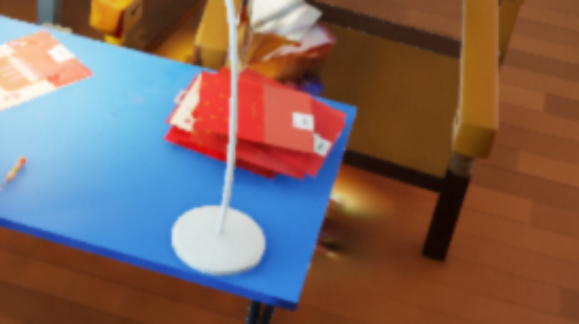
Q: Tell me how far into the scene the armchair at (425, 123) sits, measured from the camera. Use a full sentence.
A: Along the camera's viewing axis, the armchair at (425, 123) is 3.03 m out.
Q: Is the distance from the camera to the red gift bag at (295, 126) greater than the distance to the surface at (420, 155)?
A: No.
Q: Tell me how far it is between the desk lamp at (221, 242) and the cream-and-red gift bag at (28, 68). Use a full sentence.
A: As the crow flies, the desk lamp at (221, 242) to the cream-and-red gift bag at (28, 68) is 0.64 m.
Q: What distance is the cream-and-red gift bag at (28, 68) from the camera at? Use a full sentence.
A: The distance between the camera and the cream-and-red gift bag at (28, 68) comes out to 2.57 m.
Q: Which lies at a shorter distance from the camera: the surface at (486, 98) or the desk lamp at (221, 242)? Use a full sentence.
A: Between the surface at (486, 98) and the desk lamp at (221, 242), the one closer to the camera is the desk lamp at (221, 242).
Q: What's the distance to the surface at (251, 26) from the camera position? Use a full sentence.
A: The surface at (251, 26) is at a depth of 3.20 m.
Q: Can you measure the armchair at (425, 123) to the red gift bag at (295, 126)? Use a full sentence.
A: distance from the armchair at (425, 123) to the red gift bag at (295, 126) is roughly 0.66 m
Q: How distant is the surface at (73, 183) from the surface at (49, 168)? Use a full sentence.
A: From the surface at (49, 168) to the surface at (73, 183) it is 0.06 m.
